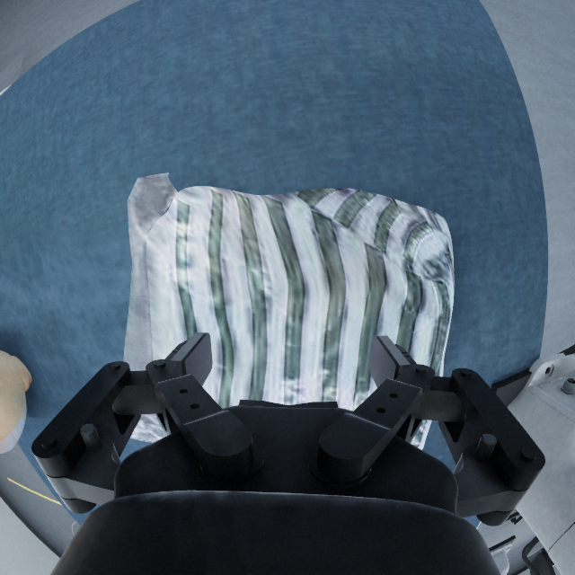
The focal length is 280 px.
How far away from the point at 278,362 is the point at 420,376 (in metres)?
0.10

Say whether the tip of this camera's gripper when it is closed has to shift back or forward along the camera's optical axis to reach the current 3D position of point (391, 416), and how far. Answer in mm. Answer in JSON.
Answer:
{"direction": "back", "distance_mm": 86}

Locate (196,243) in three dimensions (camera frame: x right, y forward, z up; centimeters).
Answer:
(-5.8, 17.2, 2.8)

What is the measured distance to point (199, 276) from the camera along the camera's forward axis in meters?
0.17

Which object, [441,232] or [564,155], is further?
[564,155]

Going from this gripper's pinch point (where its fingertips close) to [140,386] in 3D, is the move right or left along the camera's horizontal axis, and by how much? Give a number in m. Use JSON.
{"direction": "left", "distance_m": 0.058}

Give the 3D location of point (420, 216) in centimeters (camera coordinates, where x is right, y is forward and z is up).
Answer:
(9.0, 17.4, 4.9)

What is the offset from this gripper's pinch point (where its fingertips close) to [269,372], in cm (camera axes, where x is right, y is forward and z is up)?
(-1.3, 2.6, -2.2)

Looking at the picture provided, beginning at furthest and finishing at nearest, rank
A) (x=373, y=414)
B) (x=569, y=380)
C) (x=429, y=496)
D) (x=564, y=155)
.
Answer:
(x=564, y=155)
(x=569, y=380)
(x=373, y=414)
(x=429, y=496)

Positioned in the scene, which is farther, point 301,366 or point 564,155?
point 564,155

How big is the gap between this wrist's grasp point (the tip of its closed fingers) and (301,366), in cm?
3.1

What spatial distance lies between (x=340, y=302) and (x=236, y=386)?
88 mm

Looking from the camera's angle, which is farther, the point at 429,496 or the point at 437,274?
the point at 437,274

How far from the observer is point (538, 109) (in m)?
0.75

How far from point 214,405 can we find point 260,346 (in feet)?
0.34

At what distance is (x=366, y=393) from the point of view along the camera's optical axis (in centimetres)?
17.6

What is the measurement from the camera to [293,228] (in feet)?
0.56

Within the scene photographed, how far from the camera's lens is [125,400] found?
92 mm

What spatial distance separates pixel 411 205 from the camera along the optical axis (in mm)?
176

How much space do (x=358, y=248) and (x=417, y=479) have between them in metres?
0.14

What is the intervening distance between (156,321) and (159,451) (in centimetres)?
14.3

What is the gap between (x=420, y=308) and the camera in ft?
0.54

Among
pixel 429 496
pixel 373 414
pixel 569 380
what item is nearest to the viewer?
pixel 429 496

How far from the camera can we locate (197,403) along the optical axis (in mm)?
70

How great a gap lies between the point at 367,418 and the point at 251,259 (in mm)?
123

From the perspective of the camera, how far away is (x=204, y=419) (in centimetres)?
6.1

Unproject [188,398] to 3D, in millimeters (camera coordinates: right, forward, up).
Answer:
(-28, 73, -31)
